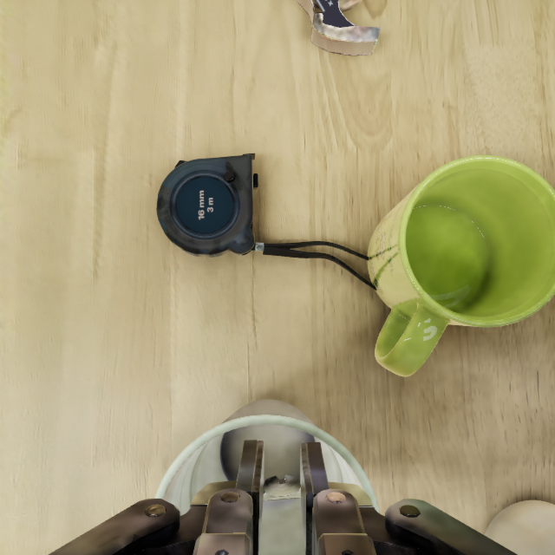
Give me the depth of the tape measure located at [223, 225].
A) 31.7 cm
B) 17.9 cm
C) 10.2 cm
Answer: A)
Looking at this photo, what's the depth of the green cup located at [433, 243]?
A) 33.8 cm
B) 66.7 cm
C) 131.8 cm
D) 260.4 cm
Answer: A)
Which one's further back, the tape dispenser located at [344, 39] or the spot at [209, 545]?
A) the spot at [209, 545]
B) the tape dispenser located at [344, 39]
Answer: B)
Let me know the depth of the spot at [107, 440].
A) 16.5 cm
B) 33.9 cm
C) 8.0 cm
D) 3.9 cm
Answer: B)
